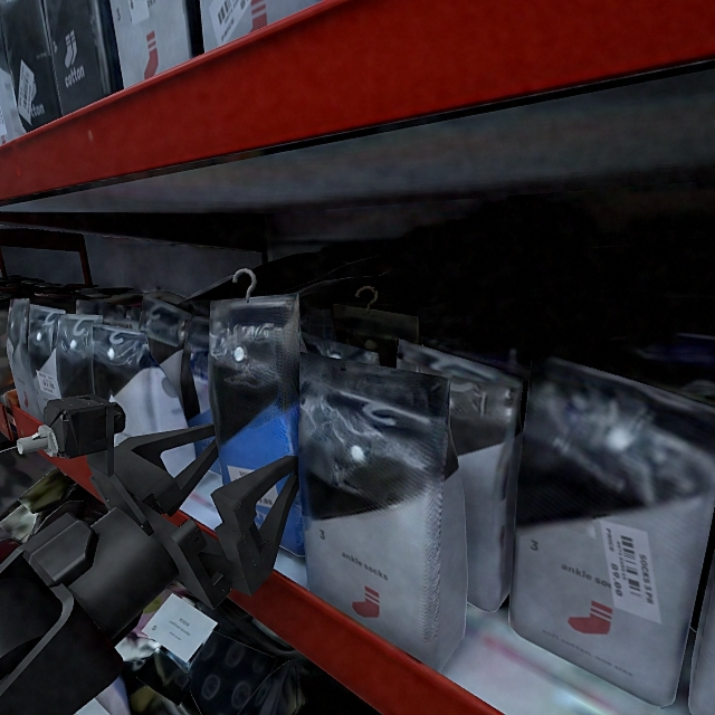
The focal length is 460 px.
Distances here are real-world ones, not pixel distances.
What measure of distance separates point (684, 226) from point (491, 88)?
50.0cm

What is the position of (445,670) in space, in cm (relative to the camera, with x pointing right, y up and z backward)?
(5.3, -19.0, -27.9)

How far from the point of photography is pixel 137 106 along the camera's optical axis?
0.282m

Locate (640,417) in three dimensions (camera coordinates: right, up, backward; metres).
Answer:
(0.145, -0.031, -0.234)

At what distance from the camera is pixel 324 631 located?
0.950ft

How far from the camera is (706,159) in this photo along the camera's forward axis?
319 mm

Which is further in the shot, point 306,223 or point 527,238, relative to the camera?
point 306,223

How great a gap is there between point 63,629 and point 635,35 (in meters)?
0.313

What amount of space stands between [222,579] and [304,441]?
3.56 inches

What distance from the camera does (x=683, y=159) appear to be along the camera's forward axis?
315 mm

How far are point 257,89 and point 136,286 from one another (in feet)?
4.314

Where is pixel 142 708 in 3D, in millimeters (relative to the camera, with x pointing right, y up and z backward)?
(-246, -402, -526)

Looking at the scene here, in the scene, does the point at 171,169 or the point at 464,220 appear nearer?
the point at 171,169

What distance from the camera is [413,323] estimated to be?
1.228ft

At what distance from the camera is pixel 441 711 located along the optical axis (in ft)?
0.784

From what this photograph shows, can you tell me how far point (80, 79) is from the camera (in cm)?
34.6

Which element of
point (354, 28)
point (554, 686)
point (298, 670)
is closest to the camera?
point (354, 28)

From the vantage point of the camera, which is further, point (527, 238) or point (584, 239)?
point (527, 238)

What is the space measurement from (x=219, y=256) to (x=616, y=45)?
104.8 cm

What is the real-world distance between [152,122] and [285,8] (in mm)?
114

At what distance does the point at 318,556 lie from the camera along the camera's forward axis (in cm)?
29.7

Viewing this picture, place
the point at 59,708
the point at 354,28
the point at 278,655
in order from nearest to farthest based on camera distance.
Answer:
the point at 354,28 → the point at 59,708 → the point at 278,655

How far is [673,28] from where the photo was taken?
0.398 feet
